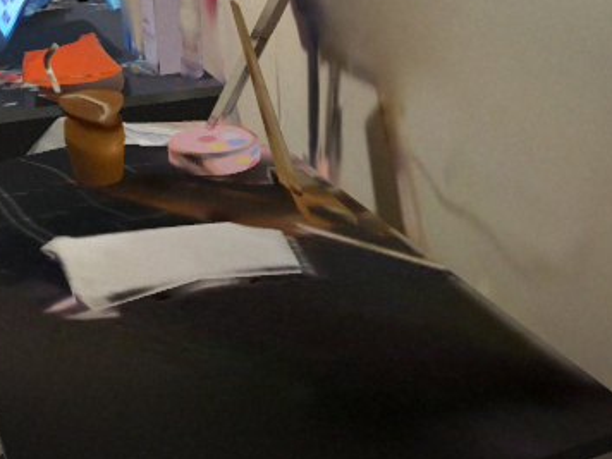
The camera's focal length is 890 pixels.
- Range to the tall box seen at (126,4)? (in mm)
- Around 1703 mm
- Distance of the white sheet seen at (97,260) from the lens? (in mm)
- Around 913 mm
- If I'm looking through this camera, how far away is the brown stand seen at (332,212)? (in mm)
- Around 1003 mm
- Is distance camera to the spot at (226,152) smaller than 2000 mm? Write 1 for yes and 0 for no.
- 1
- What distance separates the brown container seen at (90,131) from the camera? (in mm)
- Around 1077 mm
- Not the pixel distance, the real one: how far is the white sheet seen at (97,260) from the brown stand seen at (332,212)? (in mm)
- Around 268 mm
